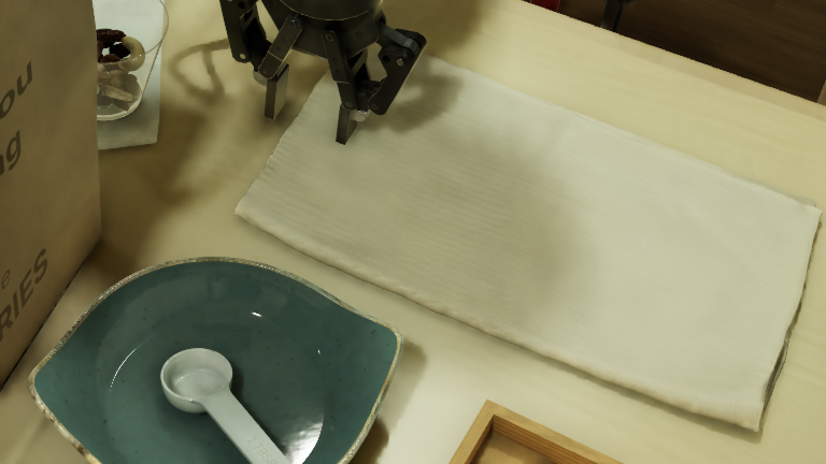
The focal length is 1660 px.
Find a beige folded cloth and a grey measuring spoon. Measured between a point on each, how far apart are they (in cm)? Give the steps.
Beige folded cloth: at (522, 257), depth ≈ 108.9 cm
Grey measuring spoon: at (187, 390), depth ≈ 98.2 cm
Gap in the image plane ≈ 21.9 cm
Depth gap = 108.9 - 98.2 = 10.7 cm
Total distance = √(gap in the image plane² + depth gap²) = √(21.9² + 10.7²) = 24.4 cm
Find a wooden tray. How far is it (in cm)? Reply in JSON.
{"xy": [526, 432], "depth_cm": 97.7}
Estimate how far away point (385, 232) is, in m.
1.090
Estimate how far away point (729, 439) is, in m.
1.021
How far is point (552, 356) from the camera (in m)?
1.040
